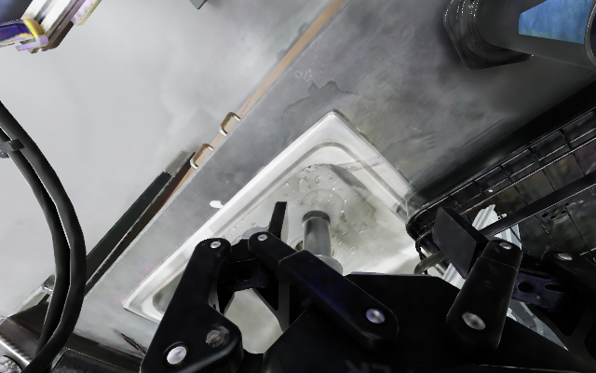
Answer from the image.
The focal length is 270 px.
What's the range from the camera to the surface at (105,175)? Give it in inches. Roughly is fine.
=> 55 inches
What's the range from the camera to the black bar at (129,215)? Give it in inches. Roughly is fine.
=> 34 inches
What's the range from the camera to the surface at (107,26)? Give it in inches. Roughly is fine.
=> 40 inches
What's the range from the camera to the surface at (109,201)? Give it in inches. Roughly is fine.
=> 59 inches
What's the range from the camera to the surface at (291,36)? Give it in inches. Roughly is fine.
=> 40 inches
